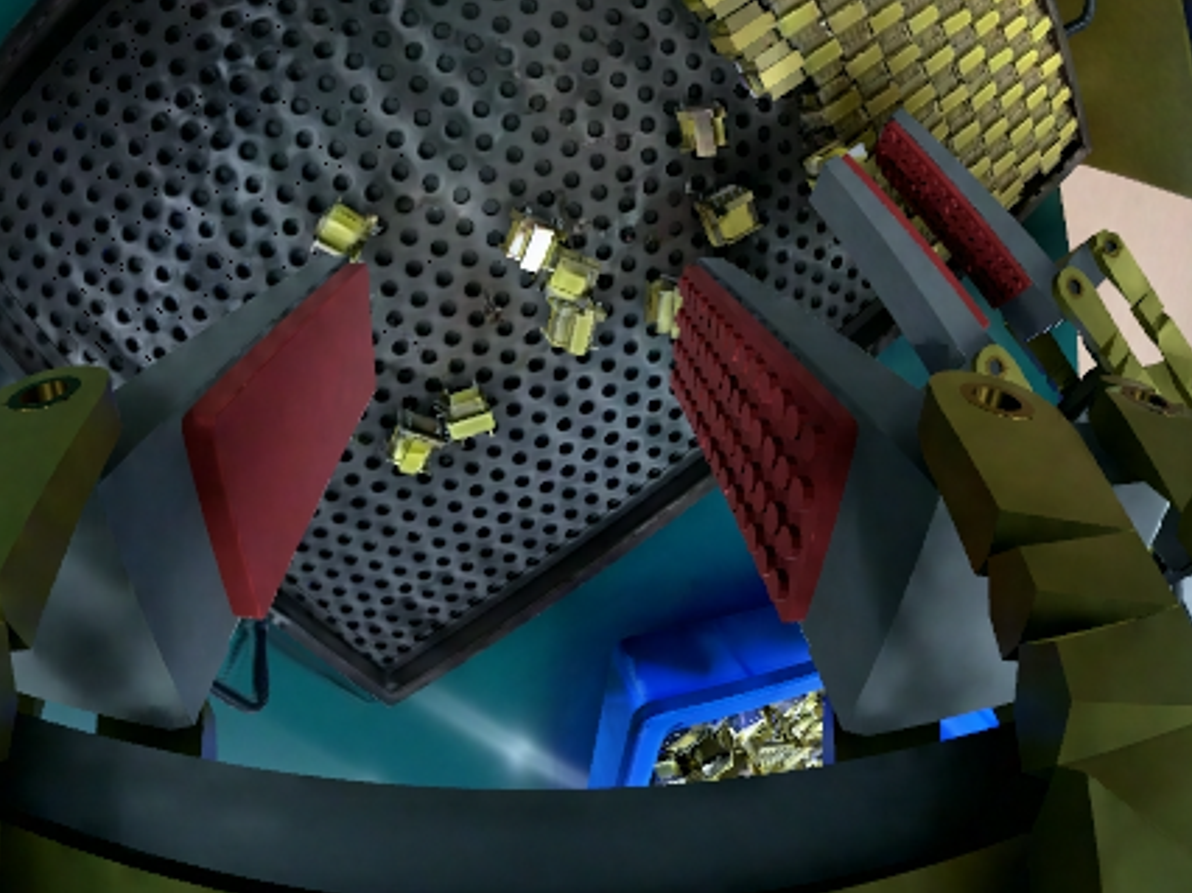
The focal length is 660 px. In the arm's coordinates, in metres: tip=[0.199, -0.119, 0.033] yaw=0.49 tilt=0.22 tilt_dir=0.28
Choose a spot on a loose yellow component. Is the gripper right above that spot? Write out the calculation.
Loose yellow component: at (351, 239)
Spot straight below the gripper: (452, 210)
Error right in the picture ≈ -0.030 m
Error up in the picture ≈ -0.003 m
Picture right, in the arm's axes = (cos(yaw), sin(yaw)) = (cos(0.49), sin(0.49)) = (0.882, 0.471)
Picture up, in the arm's axes = (-sin(yaw), cos(yaw)) = (-0.471, 0.882)
Move = error right × picture right + error up × picture up = -0.030 × (0.882, 0.471) + (-0.003) × (-0.471, 0.882) = (-0.025, -0.017) m
Goal = tip + move = (0.199, -0.119) + (-0.025, -0.017) = (0.174, -0.136) m
Length of the move = √((-0.025)² + (-0.017)²) = 0.030 m
Lined up (within 0.02 m)? 0.030 ≥ 0.02, so no
